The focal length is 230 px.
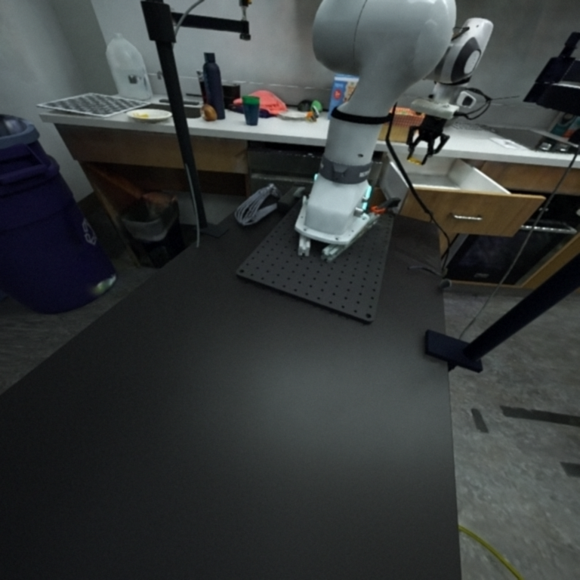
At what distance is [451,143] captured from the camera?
105.7cm

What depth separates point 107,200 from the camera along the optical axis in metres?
1.30

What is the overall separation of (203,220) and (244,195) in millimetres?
1016

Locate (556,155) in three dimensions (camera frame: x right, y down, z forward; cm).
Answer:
(118.4, -59.8, 102.5)

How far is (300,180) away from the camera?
3.568ft

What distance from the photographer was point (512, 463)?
0.96 m

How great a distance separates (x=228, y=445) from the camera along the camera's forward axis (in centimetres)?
30.2

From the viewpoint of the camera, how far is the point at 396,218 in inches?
29.52

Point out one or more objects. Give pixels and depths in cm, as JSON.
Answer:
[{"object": "waste bin", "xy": [146, 226], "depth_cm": 134.3}, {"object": "flat rectangular grid", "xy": [101, 109], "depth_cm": 105.0}, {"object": "plastic jug", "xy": [127, 67], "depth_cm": 116.4}]

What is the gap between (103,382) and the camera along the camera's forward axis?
345 millimetres

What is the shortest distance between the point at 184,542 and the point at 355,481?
197mm

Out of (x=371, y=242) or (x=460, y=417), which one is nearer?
(x=371, y=242)

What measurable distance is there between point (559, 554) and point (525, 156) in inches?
58.38

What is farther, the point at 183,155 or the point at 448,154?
the point at 448,154

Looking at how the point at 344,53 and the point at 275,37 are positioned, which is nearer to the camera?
the point at 344,53

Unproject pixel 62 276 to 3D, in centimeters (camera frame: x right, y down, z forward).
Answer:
(-117.7, -6.8, 119.5)

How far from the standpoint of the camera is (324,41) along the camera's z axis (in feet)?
1.39

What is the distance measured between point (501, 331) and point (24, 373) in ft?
5.75
